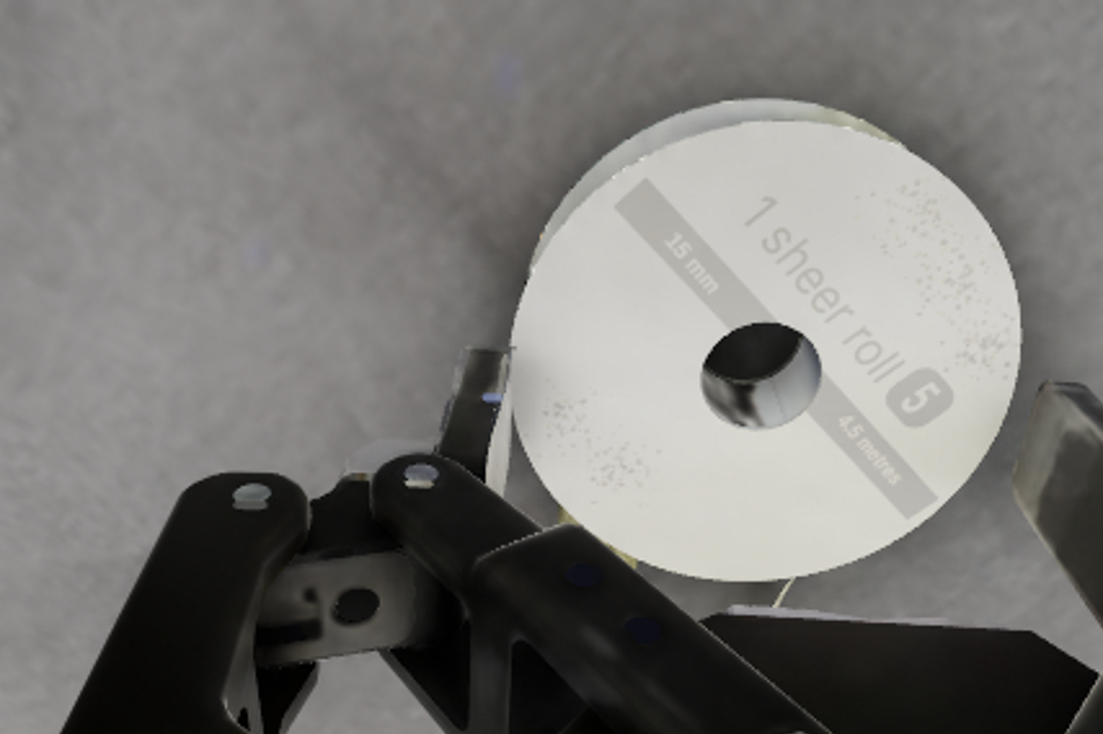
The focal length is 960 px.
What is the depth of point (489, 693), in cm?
10.0
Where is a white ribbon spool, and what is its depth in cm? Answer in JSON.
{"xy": [848, 249], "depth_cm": 14.7}
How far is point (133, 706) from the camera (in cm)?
8.0
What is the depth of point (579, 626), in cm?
8.6
